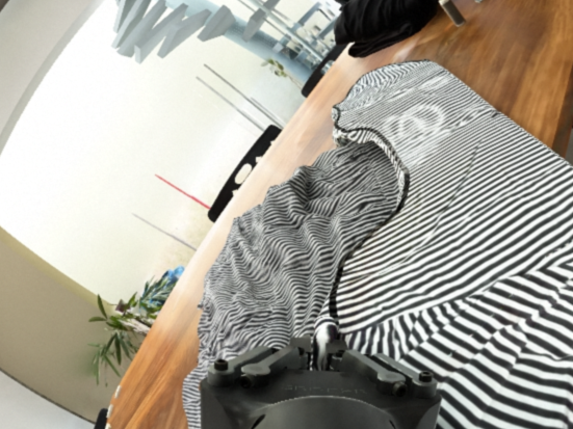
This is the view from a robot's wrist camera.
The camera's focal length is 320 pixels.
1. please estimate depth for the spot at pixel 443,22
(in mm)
Looks like 517 millimetres.
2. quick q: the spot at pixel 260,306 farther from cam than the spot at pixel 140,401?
no
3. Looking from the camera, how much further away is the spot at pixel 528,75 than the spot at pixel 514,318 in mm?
142 millimetres more distance.
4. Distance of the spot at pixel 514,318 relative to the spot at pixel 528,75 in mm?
Around 299 millimetres.
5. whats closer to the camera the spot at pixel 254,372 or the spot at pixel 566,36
That's the spot at pixel 254,372.
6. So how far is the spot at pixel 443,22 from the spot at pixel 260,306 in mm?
Estimated: 627 millimetres.
